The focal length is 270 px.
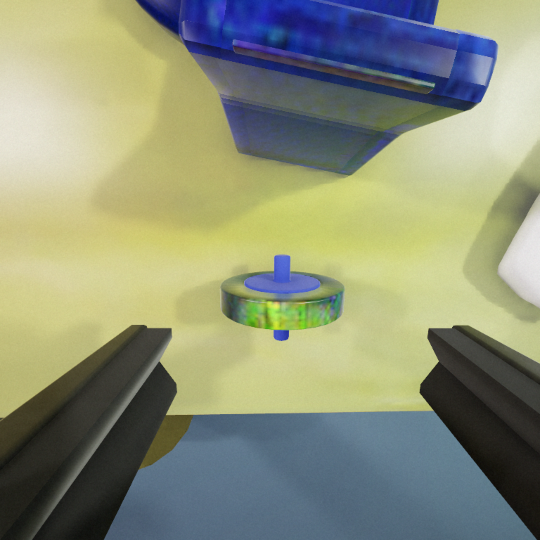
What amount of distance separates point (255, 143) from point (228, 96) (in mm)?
39

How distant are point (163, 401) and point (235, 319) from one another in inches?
1.80

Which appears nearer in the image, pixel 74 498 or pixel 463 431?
pixel 74 498

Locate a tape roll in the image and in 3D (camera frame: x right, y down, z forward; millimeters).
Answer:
[278,298], at (4, 12, 110)

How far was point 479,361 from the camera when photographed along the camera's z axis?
0.205ft

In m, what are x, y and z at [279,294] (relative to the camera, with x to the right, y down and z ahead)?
(0.004, 0.011, 0.115)

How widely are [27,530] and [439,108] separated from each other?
100 millimetres

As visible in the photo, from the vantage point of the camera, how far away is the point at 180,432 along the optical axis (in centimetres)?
65.9

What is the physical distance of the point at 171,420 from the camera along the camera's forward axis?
65.1cm

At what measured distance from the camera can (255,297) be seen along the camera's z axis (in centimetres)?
11.2

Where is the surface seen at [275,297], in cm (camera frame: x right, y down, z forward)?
(0.2, 1.1, 11.2)

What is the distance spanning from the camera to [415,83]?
55 millimetres

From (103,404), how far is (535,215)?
7.66 inches

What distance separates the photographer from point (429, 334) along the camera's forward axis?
0.259 ft

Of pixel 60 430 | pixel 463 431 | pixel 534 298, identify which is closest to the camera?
pixel 60 430

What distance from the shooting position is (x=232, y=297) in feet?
0.377

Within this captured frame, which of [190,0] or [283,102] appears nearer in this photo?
[190,0]

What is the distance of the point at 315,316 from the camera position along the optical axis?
109mm
